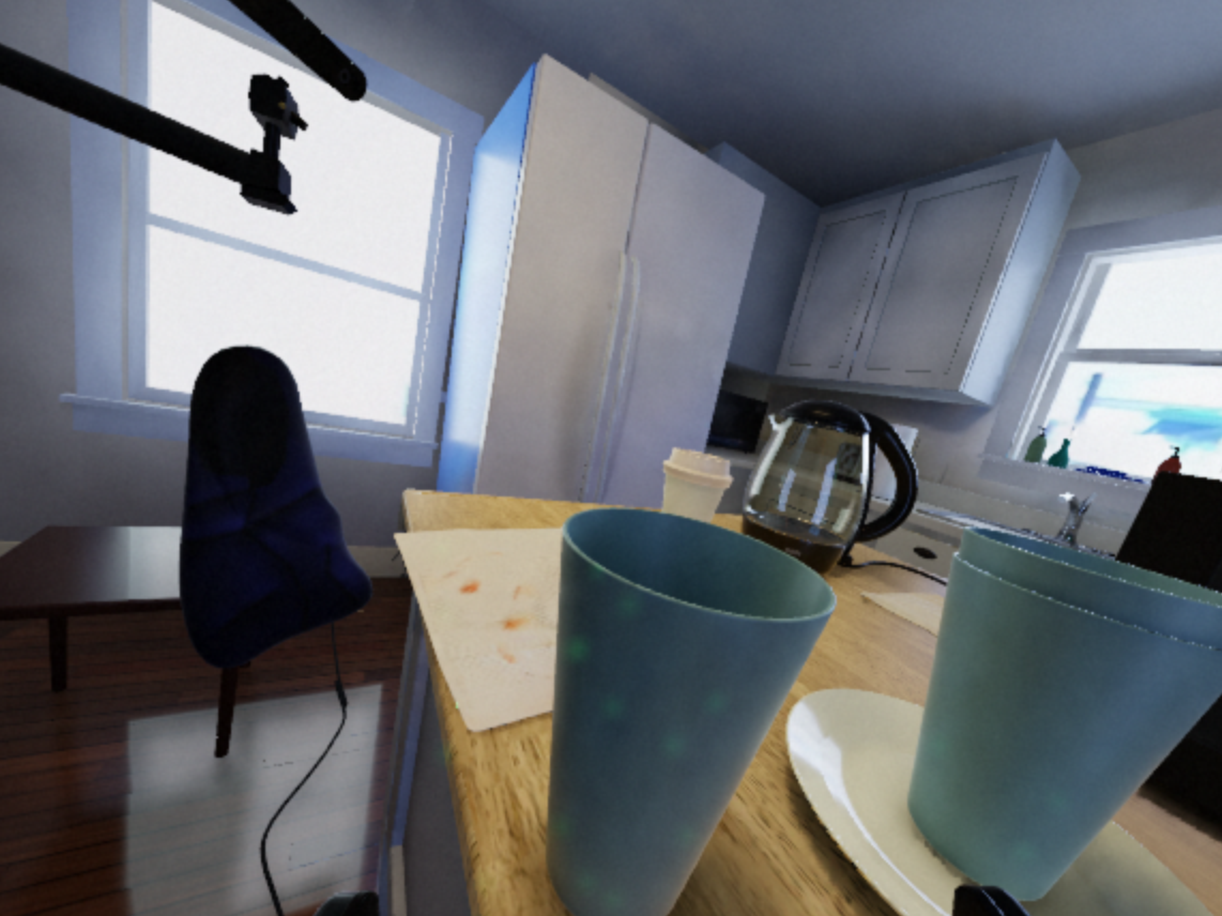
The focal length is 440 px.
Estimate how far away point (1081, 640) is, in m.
0.152
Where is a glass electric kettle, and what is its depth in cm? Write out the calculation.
Location: (833, 474)
Endpoints: (755, 461), (906, 515)
Span in the image = √((906 − 755)² + (515 − 461)²) = 160 px
Real span ≈ 21.1 cm
Distance = focal length × real span ÷ span in the image = 440 × 21.1 ÷ 160 = 58.0 cm
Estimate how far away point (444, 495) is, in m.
0.563
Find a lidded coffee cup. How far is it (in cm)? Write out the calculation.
Location: (703, 469)
Endpoints: (666, 460), (731, 476)
Span in the image = √((731 − 666)² + (476 − 460)²) = 67 px
Real span ≈ 8.4 cm
Distance = focal length × real span ÷ span in the image = 440 × 8.4 ÷ 67 = 55.2 cm
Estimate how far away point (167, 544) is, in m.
1.124
